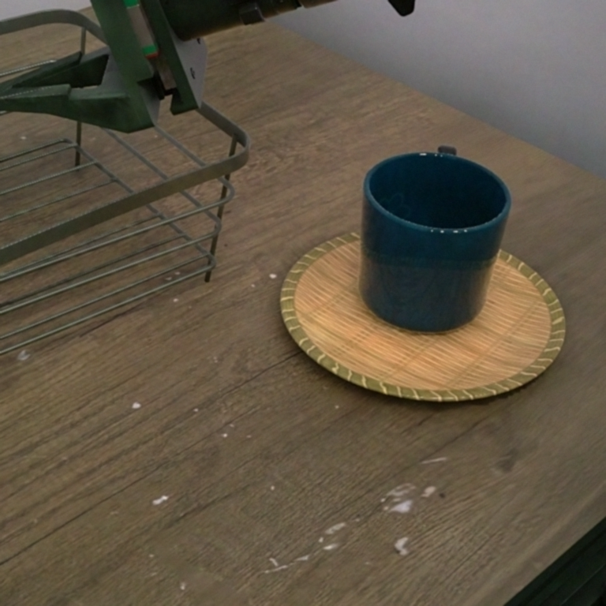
Measured point to point, the grey wire dish rack near (188,181) and the dark blue mug near (428,277) are 15.4cm apart.
The distance between the lens and the grey wire dish rack near (188,181) is 70.1cm.
Measured from the camera, the dark blue mug near (428,277) is 72.3cm away.
The camera sees the point at (136,498) at a depth of 64.8cm.
